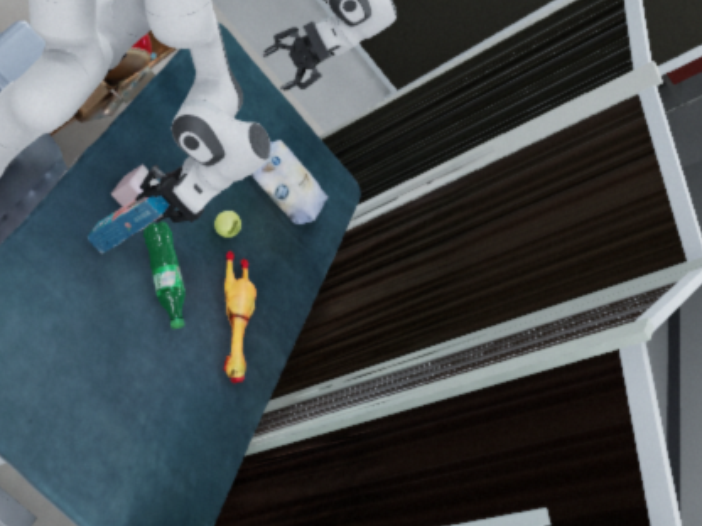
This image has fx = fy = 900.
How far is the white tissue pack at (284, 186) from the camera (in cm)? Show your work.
Real span ≈ 13.2 cm
Edges: (272, 198), (306, 168)
Span in the image = sqrt((306 - 272)^2 + (198 - 168)^2) = 45 px
Depth = focal length * real span / span in the image = 900 * 13.2 / 45 = 264.0 cm
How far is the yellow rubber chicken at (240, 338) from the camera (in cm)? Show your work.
Real span ≈ 25.4 cm
Edges: (240, 278), (240, 382)
Span in the image = 382 - 278 = 104 px
Depth = focal length * real span / span in the image = 900 * 25.4 / 104 = 219.8 cm
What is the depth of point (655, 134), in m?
2.147
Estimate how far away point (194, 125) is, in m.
1.598
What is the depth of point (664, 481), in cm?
140.7
